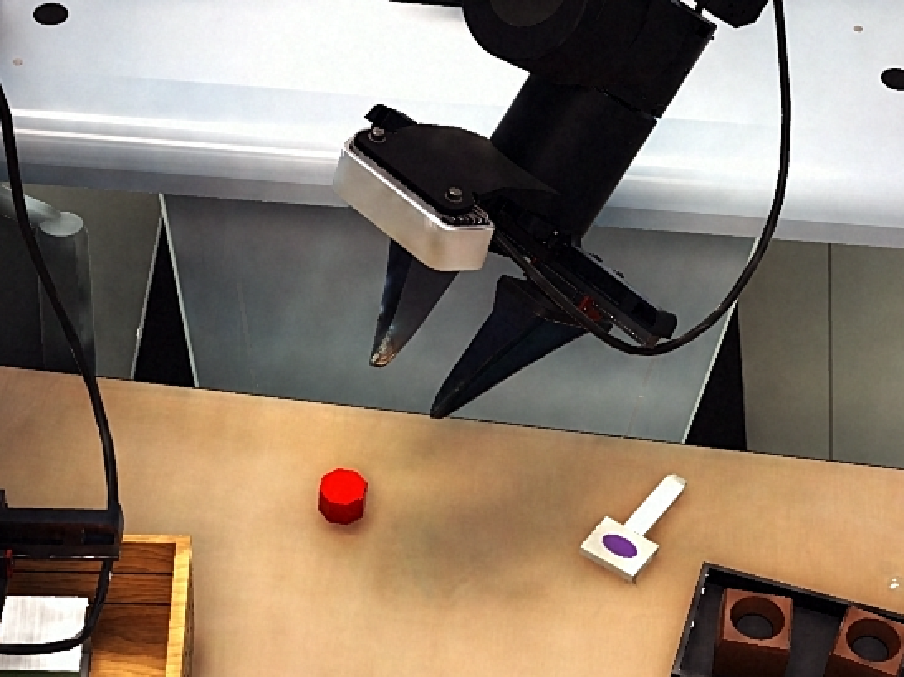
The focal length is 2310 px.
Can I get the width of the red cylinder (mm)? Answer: 20 mm.
